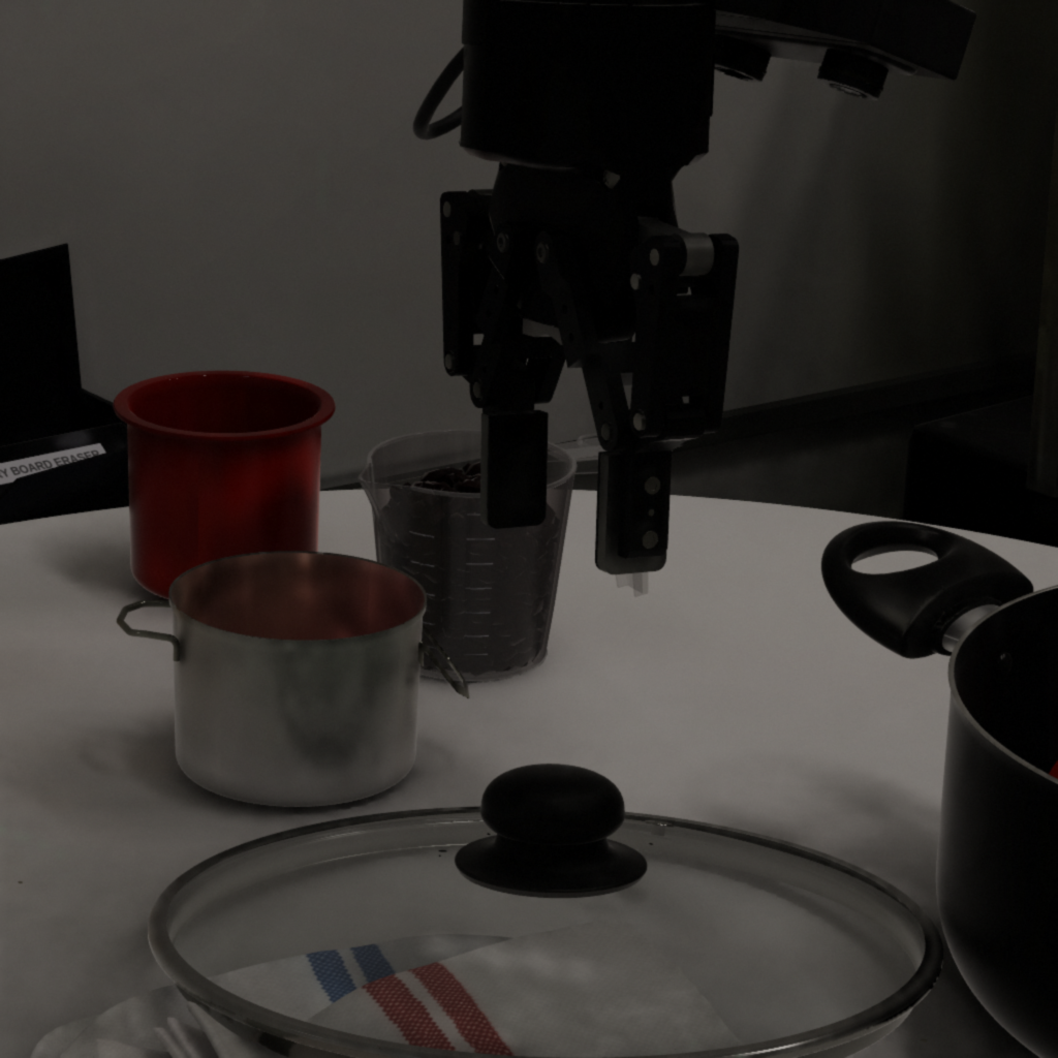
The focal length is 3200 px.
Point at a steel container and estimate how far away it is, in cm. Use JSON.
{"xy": [335, 674], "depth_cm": 112.6}
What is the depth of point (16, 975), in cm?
101.8
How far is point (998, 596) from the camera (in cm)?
110.4
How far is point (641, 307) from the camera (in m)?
0.908
